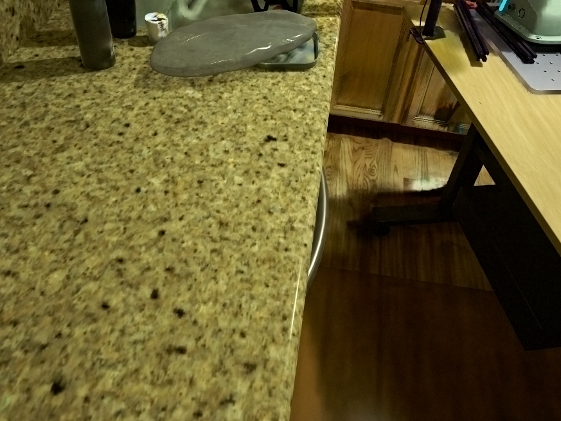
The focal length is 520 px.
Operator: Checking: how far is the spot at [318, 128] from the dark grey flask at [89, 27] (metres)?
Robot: Roughly 0.451 meters in a straight line.
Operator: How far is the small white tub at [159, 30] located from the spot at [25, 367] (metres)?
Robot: approx 0.722 meters
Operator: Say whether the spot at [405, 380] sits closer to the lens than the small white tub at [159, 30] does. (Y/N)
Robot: N
